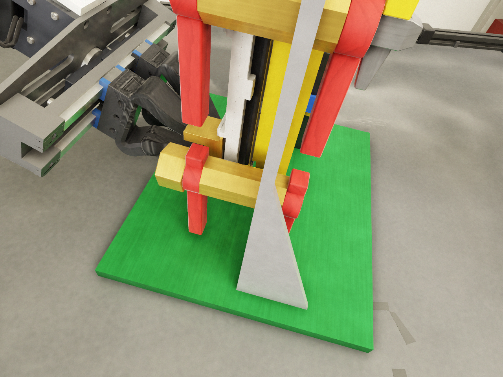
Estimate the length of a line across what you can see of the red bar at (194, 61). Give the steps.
Real size ≈ 1.2 cm
Edges: (178, 64), (210, 60)
Size in the image = √((210 - 178)² + (64 - 60)²) = 32 px
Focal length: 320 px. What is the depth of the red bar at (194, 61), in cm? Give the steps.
Distance = focal length × real size / size in the image = 320 × 1.2 / 32 = 12.0 cm
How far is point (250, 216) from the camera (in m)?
0.23
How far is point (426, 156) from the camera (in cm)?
31.1
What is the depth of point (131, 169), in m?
0.25
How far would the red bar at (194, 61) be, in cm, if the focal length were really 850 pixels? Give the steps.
Distance = focal length × real size / size in the image = 850 × 1.2 / 32 = 31.9 cm
